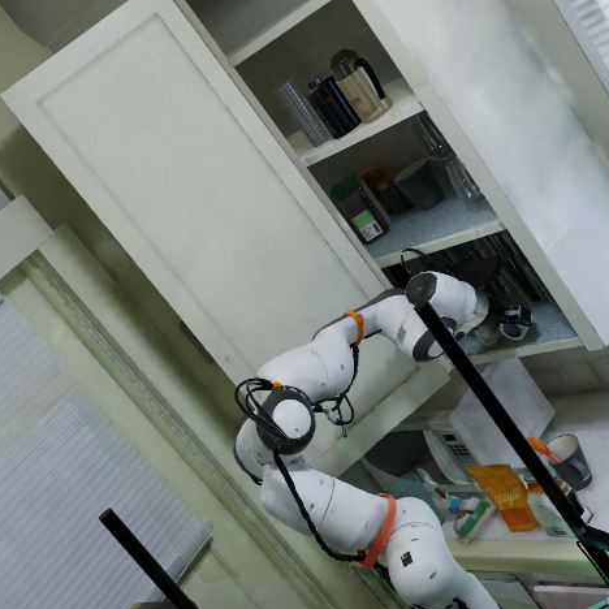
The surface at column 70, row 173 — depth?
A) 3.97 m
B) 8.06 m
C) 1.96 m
C
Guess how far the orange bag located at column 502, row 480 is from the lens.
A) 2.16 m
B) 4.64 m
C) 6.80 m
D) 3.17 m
A
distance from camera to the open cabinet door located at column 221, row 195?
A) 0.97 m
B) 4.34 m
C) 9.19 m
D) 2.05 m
D
